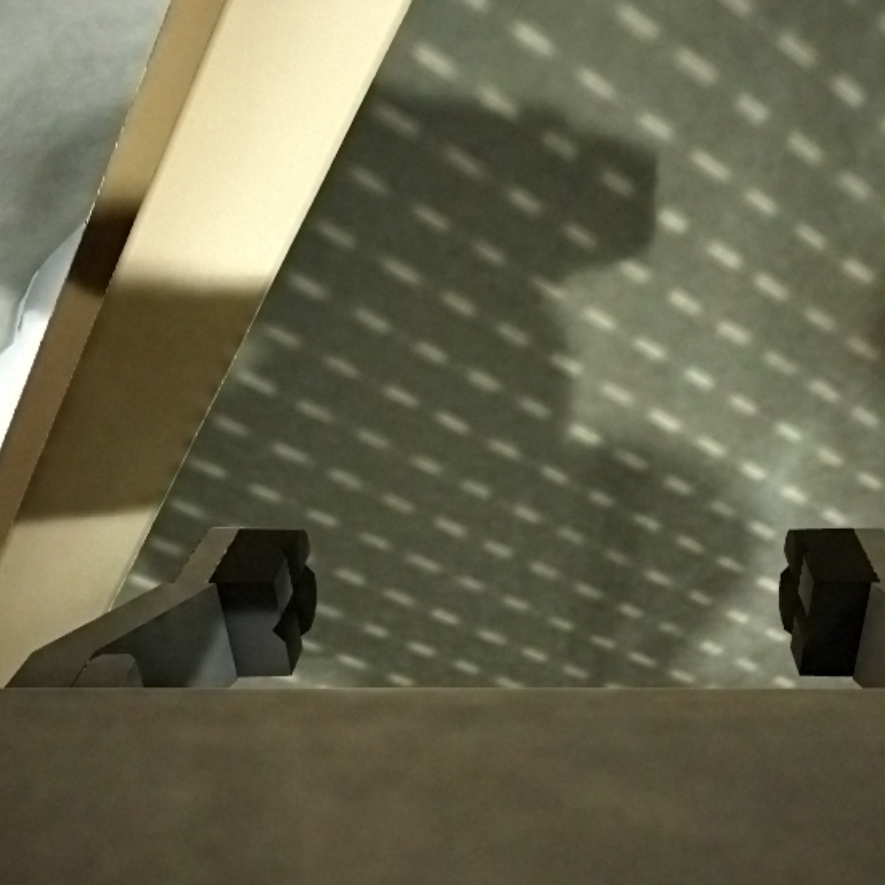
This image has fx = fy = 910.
Query: How much does the wrist need to advance for the fingertips to be even with point 746,680?
A: 265 millimeters
B: 448 millimeters
Result: A
Query: What left-right shift would put the TCP in line with point 48,153?
A: 141 millimeters to the left
B: 141 millimeters to the right
Result: A
Query: Gripper vs point 48,153 in the camera picture: move up or move down to point straight at it?
A: up
B: down
Result: A
Query: Which way must you shift to be aligned with point 746,680: left or right?
A: left
B: right
Result: B
Query: how far ahead along the gripper direction is point 48,153
A: 137 millimeters
B: 57 millimeters
C: 89 millimeters
Result: A
Query: vertical gripper-frame offset to point 746,680?
A: 266 millimeters up
B: 266 millimeters down
Result: B
